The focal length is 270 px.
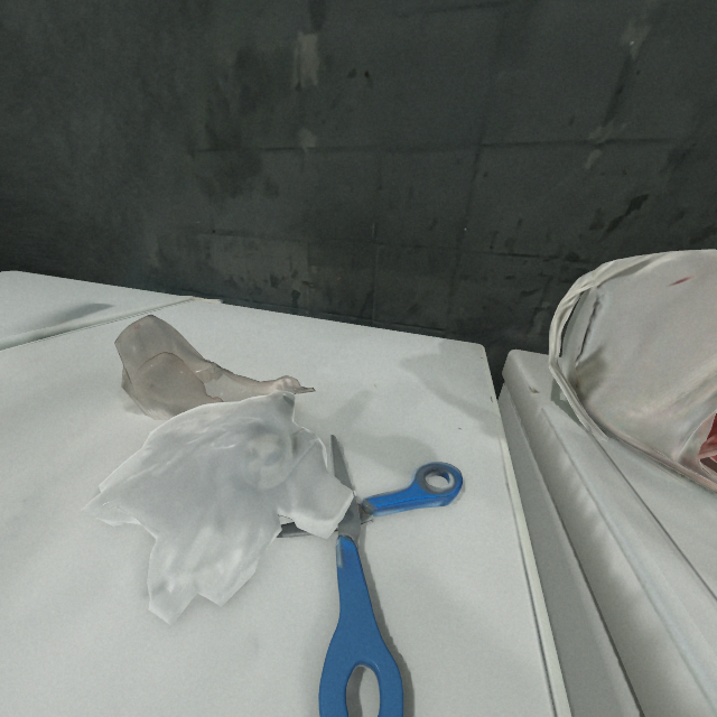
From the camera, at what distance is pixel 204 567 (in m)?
0.163

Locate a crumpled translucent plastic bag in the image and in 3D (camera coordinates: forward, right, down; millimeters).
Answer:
(252, 476), at (172, -68, 76)

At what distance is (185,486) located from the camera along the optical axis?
0.169m

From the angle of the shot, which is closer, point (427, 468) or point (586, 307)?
point (427, 468)

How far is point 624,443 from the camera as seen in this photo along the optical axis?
0.270m

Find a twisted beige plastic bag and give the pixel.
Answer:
(149, 374)

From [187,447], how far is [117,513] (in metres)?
0.056

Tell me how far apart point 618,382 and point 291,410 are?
33.0 cm

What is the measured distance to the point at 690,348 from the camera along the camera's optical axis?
21.1 centimetres

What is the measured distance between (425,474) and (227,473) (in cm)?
16.1

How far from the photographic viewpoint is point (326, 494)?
0.693 feet

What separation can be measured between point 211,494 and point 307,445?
9.5 centimetres

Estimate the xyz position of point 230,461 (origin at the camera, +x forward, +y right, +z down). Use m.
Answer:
(0.168, -0.081, 0.064)

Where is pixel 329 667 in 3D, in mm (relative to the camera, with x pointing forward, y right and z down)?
(131, -14, 151)

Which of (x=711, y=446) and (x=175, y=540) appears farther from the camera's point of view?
(x=711, y=446)

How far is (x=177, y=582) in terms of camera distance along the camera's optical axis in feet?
0.518

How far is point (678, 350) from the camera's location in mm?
218

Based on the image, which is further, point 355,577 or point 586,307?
point 586,307

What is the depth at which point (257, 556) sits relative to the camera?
0.172m

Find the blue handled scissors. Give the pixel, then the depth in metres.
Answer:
(348,649), 0.136 metres
